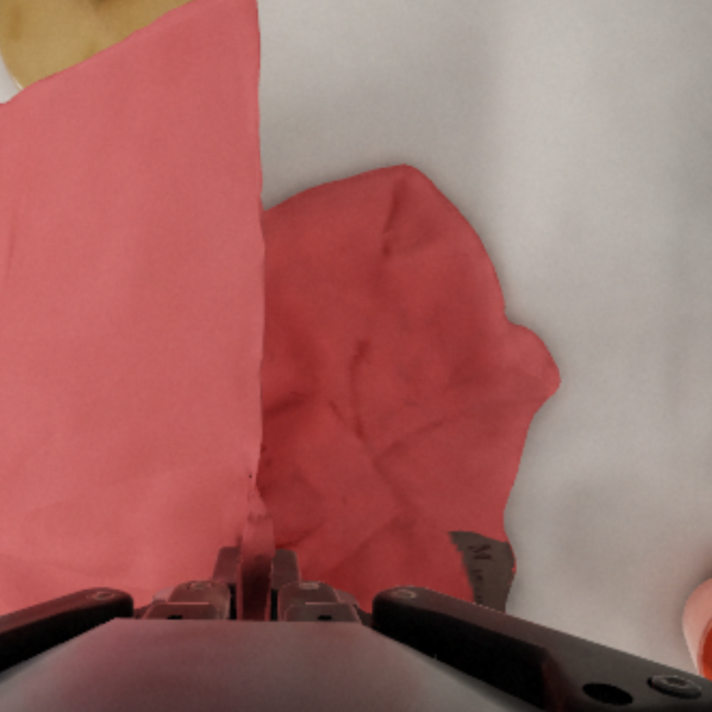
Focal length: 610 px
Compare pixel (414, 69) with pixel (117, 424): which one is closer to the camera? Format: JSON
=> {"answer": "pixel (117, 424)"}
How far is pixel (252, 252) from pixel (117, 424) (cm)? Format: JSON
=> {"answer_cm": 7.0}
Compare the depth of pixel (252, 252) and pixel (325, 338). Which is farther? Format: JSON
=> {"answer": "pixel (325, 338)"}
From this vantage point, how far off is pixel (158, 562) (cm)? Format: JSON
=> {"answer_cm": 17.8}
